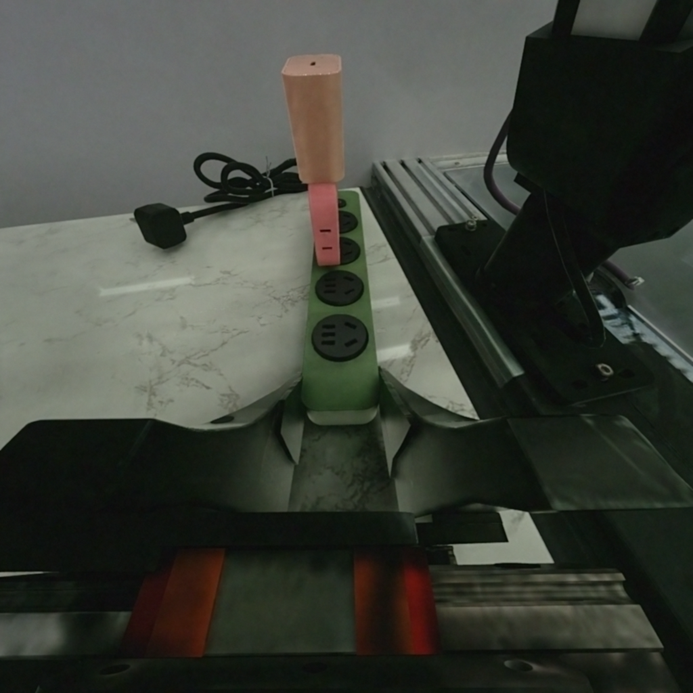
Between the pink block at <321, 206> and the black coiled cord at <168, 231>, the one that comes first in depth is the pink block.
Between point <432, 532> and the green block at <346, 392>, the one that comes first in depth is point <432, 532>.
Between point <520, 150> and point <528, 381>, the one that comes first in depth is point <520, 150>.
Between point <86, 225> and point <5, 262>, the one that comes first in depth is point <5, 262>.
